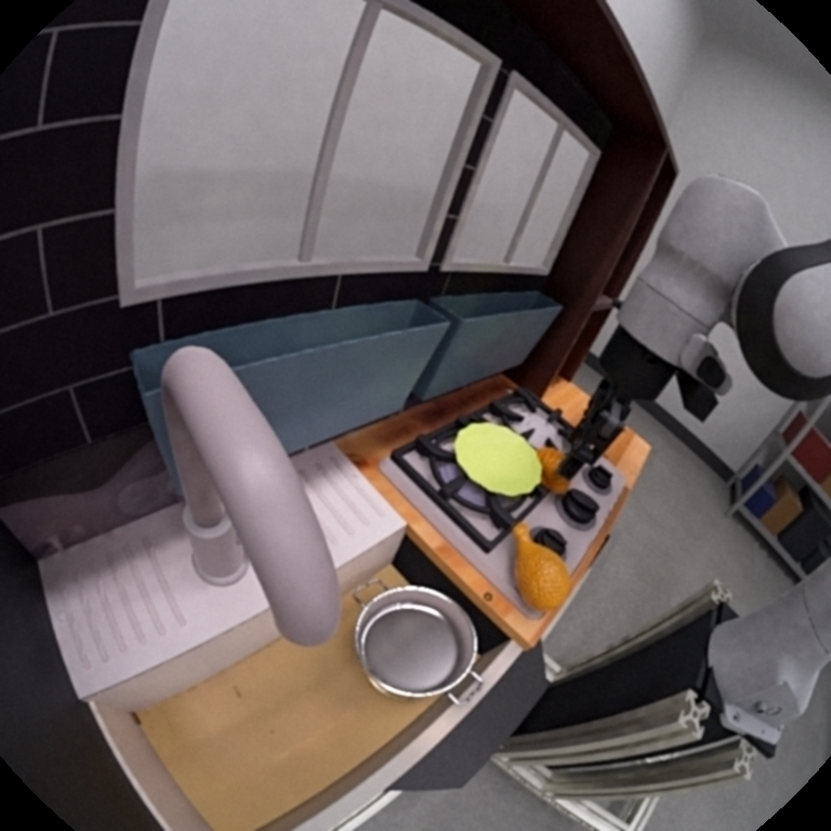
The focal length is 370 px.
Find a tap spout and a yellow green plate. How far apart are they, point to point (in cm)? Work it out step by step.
Tap spout: at (215, 463), depth ≈ 9.1 cm
Yellow green plate: at (511, 472), depth ≈ 39.8 cm
Difference in the image plane ≈ 16.9 cm
Depth difference = 39.8 - 9.1 = 30.7 cm
Distance = sqrt(difference in the image plane^2 + depth difference^2) = sqrt(16.9^2 + 30.7^2) = 35.0 cm
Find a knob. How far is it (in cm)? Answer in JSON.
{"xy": [580, 514], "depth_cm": 39.1}
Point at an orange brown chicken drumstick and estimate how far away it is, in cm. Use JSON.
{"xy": [539, 566], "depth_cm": 29.0}
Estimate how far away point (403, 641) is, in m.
0.301
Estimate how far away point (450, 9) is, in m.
0.145
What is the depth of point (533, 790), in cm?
43.3
